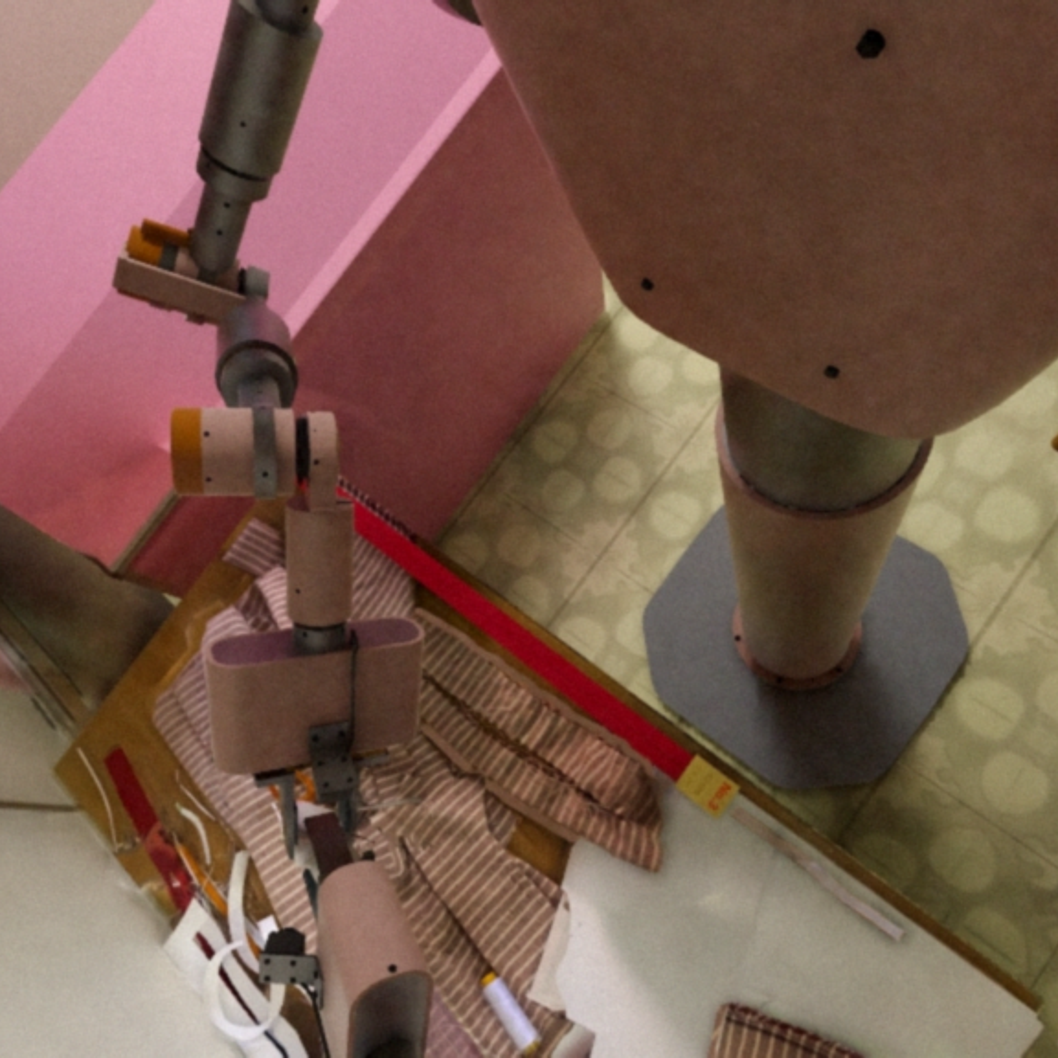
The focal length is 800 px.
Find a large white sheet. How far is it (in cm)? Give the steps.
Position in the image: (697, 911)
Opposite edges: (569, 900), (747, 945)
Apparent size = √((747 − 569)² + (945 − 900)²) = 184 px
Physical size ≈ 14.1 cm
Depth = focal length × physical size ÷ apparent size = 800 × 14.1 ÷ 184 = 61.3 cm
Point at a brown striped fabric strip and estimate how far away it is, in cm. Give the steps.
Position in the image: (471, 689)
Opposite edges: (499, 796), (562, 702)
Apparent size = √((562 − 499)² + (796 − 702)²) = 113 px
Physical size ≈ 9.9 cm
Depth = focal length × physical size ÷ apparent size = 800 × 9.9 ÷ 113 = 70.1 cm
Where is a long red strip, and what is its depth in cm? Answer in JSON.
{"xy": [697, 783], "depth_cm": 66.0}
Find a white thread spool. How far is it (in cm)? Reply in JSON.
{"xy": [520, 1040], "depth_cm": 62.3}
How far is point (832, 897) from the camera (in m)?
0.61
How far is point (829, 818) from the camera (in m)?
1.30
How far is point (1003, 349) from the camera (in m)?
0.32
